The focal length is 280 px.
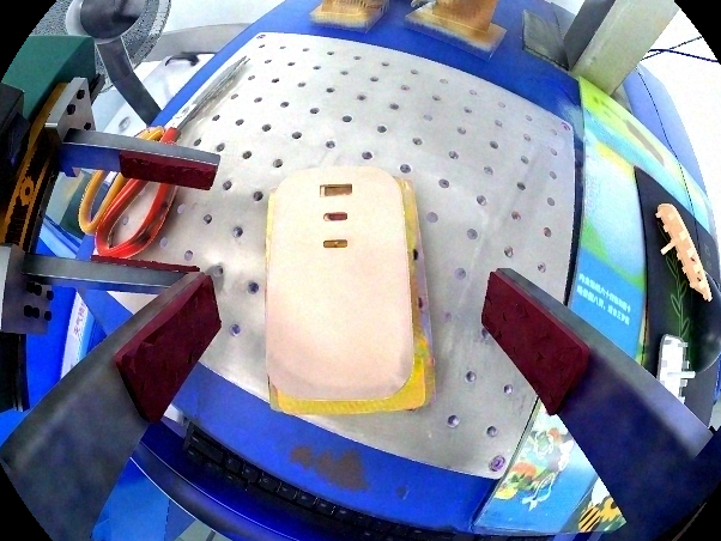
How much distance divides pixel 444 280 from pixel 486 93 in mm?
157

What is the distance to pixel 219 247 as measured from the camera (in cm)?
14.5

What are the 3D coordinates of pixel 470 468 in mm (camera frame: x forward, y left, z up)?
(115, -57, -103)

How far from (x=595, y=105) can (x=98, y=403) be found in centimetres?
36.9

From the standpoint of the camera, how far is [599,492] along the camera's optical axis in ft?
0.33

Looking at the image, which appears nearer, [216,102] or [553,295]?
[553,295]

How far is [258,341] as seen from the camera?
13.2cm

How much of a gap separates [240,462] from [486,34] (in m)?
0.47

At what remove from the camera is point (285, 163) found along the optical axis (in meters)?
0.16

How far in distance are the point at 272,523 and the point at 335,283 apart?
244mm

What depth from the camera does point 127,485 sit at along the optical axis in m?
0.25

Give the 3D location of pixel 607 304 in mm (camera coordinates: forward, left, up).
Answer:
(134, -160, -22)

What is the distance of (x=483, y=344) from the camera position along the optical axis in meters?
0.13

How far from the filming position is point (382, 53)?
0.611 feet

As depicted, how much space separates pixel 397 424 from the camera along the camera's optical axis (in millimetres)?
122

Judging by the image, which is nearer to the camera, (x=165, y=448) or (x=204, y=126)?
(x=204, y=126)
